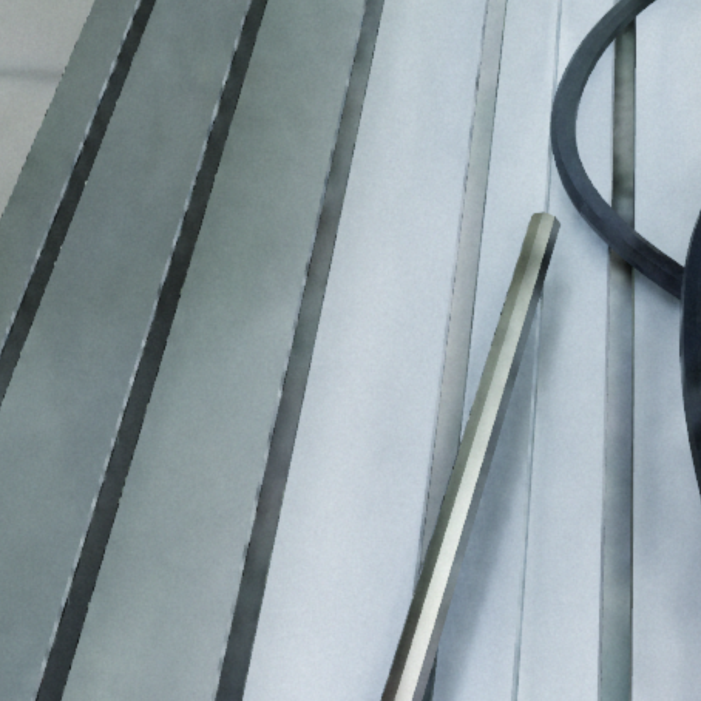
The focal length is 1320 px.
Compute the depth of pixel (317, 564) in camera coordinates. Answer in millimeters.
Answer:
225 mm.
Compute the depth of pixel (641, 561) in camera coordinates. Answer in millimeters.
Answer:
212 mm.
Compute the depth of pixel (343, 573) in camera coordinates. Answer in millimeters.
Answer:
223 mm.
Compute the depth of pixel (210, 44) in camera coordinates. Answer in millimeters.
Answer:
316 mm.
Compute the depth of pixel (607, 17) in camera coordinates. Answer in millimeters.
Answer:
286 mm.
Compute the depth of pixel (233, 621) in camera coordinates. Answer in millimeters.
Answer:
223 mm.
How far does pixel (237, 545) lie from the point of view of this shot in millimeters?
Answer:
230 mm.
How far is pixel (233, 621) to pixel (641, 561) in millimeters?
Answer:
67 mm.
